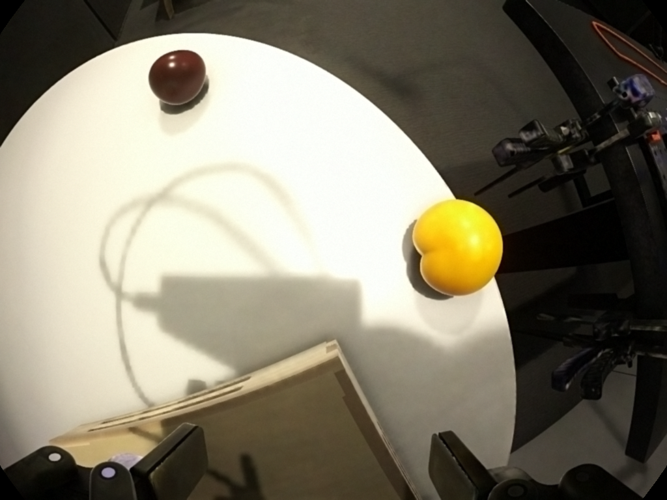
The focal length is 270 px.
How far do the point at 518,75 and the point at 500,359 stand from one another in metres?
1.71

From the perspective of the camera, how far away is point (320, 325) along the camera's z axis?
182mm

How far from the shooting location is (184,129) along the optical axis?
7.89 inches

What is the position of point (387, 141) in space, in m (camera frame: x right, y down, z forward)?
(0.042, -0.086, 0.202)

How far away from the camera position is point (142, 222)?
189mm

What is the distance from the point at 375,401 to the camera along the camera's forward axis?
0.18 m

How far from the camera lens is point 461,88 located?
3.492ft

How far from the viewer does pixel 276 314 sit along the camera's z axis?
18.3cm

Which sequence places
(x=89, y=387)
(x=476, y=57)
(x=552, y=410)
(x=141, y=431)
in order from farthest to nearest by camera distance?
(x=476, y=57)
(x=552, y=410)
(x=89, y=387)
(x=141, y=431)

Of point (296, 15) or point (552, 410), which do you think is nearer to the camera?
point (552, 410)

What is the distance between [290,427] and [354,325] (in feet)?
0.27

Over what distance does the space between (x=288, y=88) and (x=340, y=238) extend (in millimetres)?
140

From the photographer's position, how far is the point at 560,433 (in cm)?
74.1

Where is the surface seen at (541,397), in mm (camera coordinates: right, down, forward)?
(949, 673, 865)

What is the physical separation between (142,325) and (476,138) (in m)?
1.28

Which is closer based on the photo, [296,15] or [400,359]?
[400,359]

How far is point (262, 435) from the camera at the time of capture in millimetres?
122
